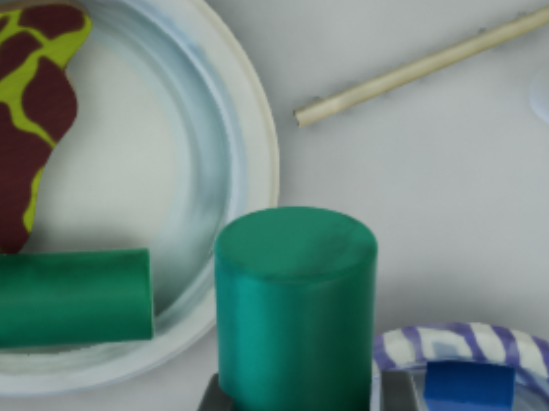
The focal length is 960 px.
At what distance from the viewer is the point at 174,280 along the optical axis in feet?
1.04

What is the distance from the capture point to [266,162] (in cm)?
29.7

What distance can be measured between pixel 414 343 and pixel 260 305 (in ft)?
0.54

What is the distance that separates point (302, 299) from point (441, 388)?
0.594ft

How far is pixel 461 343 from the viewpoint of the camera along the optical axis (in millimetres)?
318

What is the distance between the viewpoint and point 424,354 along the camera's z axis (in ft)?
1.05

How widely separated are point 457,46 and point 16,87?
0.14 m

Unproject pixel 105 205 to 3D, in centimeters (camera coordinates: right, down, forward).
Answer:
(-5.4, 0.0, 31.1)

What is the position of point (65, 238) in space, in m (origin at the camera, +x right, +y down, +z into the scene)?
(-0.067, 0.011, 0.313)

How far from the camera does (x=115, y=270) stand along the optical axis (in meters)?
0.29

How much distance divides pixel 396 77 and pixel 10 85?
4.59 inches

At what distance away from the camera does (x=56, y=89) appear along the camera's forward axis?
0.28 metres

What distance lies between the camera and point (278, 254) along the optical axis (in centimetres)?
16.7

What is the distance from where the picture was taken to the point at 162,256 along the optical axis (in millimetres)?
319
